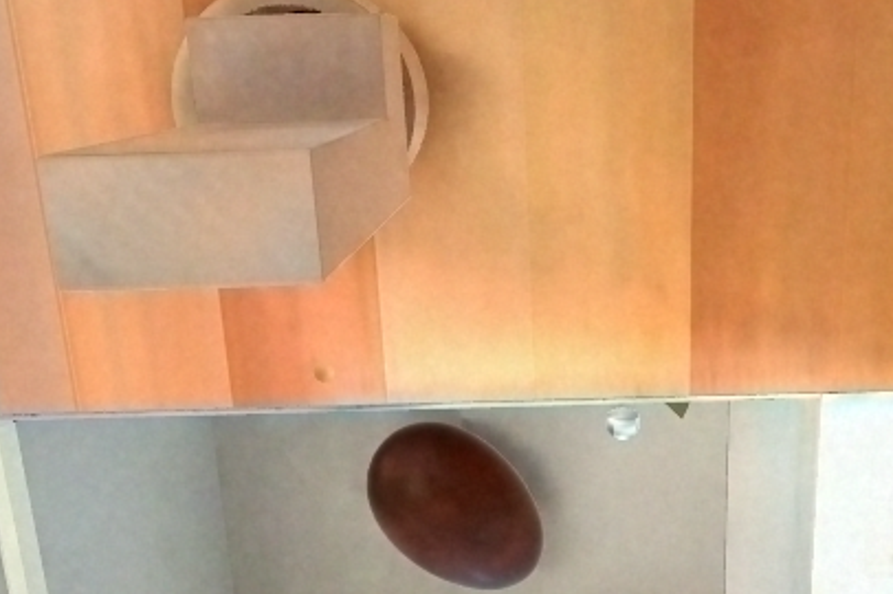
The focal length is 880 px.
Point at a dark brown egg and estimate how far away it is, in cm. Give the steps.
Location: (471, 515)
Edges: (385, 438), (525, 578)
Apparent size = √((525 - 385)² + (578 - 438)²) = 198 px
Physical size ≈ 5.8 cm
Depth = focal length · physical size / apparent size = 880 · 5.8 / 198 = 25.8 cm
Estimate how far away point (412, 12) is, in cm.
15.5
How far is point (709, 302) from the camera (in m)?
0.170
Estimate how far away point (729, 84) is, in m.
0.160
